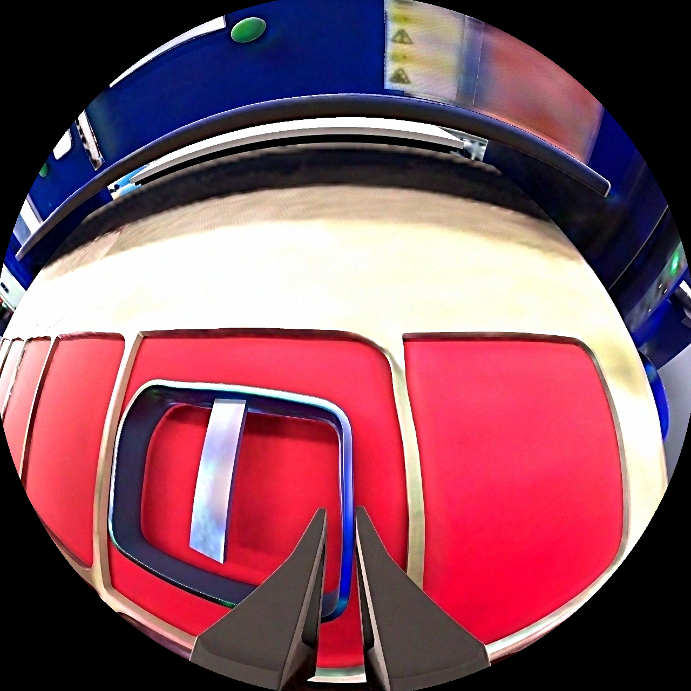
Checking: how far is the beige slab at (310,272) from my camera right now?

17.6 cm.

So how far is pixel (243,250) from the beige slab at (310,272)?

7.5 cm.

What is the direct line distance between pixel (517,467) and pixel (137,202)?

75.0 cm.

Which one's nearer, pixel (137,202) or pixel (210,261)?

Pixel (210,261).

Is the gap between the camera and pixel (243,250) smaller than 30 cm? True or false?

True.

Is it more than 8 cm from the camera to pixel (373,321)? True or false?

True.

